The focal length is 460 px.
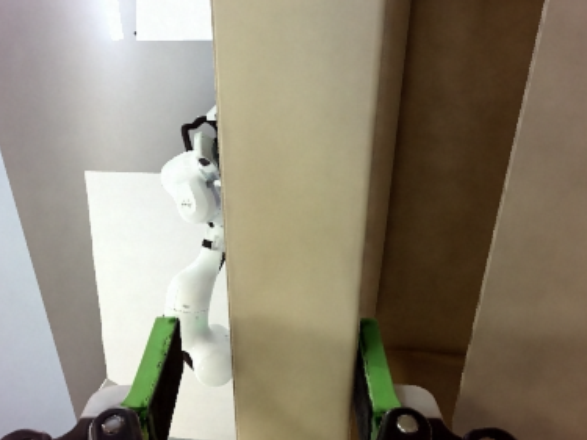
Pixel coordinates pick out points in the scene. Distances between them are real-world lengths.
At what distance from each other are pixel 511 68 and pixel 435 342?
22.2 centimetres

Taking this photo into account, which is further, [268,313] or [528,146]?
[268,313]

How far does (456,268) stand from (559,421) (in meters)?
0.218

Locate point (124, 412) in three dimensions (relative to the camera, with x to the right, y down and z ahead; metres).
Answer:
(-0.043, 0.048, 0.114)

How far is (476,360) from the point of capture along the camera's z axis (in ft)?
0.462

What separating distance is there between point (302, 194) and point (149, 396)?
0.068 meters

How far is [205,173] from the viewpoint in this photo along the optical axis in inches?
42.23

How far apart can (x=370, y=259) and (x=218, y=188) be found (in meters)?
0.862

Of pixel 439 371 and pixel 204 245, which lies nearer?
pixel 439 371

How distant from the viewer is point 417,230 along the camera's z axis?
13.75 inches

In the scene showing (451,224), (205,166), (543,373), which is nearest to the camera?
(543,373)

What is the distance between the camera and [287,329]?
5.57 inches

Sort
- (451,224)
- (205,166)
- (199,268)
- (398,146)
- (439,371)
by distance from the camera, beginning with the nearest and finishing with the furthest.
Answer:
(398,146) → (451,224) → (439,371) → (205,166) → (199,268)

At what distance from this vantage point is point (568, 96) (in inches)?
4.20

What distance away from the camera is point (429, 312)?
37.9 cm

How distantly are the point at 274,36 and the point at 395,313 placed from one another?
31.3cm

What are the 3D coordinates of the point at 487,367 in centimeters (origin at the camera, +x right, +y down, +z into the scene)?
(5.9, 4.5, 14.1)

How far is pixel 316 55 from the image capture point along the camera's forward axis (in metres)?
0.105

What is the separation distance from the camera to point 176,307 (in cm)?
110.2

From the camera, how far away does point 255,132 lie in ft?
0.393

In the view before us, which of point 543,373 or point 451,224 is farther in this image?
point 451,224

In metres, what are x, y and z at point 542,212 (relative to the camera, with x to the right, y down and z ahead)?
(0.063, -0.002, 0.119)

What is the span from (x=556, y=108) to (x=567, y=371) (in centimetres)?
8.1
